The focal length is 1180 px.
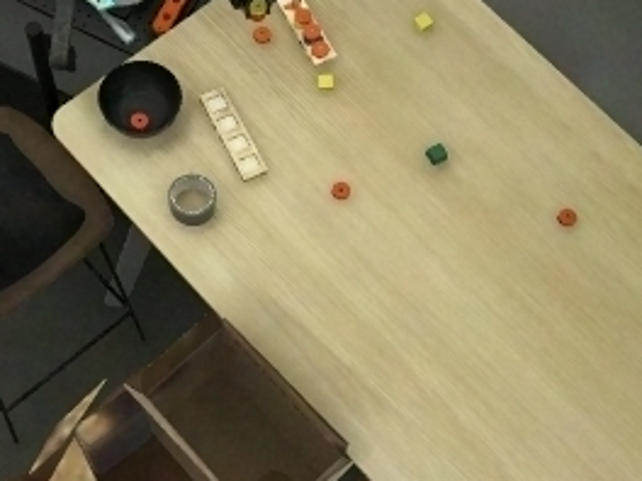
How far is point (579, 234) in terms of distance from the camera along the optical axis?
7.912 ft

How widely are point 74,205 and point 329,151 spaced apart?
597mm

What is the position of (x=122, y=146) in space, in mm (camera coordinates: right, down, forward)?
(-404, -191, 2402)

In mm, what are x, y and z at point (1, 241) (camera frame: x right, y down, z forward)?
(-655, 2, 2395)

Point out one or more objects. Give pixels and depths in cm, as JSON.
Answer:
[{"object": "black bowl", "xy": [151, 95], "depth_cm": 245.2}, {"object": "wooden rack", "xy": [249, 161], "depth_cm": 240.7}, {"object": "carton", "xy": [217, 411], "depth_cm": 245.5}]

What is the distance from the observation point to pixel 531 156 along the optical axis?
247.4 centimetres

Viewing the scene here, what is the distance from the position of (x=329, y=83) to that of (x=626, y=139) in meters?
0.629

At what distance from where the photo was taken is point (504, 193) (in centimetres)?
243.5

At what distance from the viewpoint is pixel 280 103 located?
2.475m

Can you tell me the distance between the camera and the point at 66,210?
2.565m

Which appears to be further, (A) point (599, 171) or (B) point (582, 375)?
(A) point (599, 171)

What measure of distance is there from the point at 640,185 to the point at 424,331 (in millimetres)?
565

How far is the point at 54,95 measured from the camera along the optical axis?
252.5 centimetres

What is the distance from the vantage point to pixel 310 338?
227.1 centimetres

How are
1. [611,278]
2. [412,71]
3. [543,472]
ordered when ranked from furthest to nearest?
1. [412,71]
2. [611,278]
3. [543,472]

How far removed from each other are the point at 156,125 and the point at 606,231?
938mm

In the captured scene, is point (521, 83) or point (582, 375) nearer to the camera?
point (582, 375)

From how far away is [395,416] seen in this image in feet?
7.297
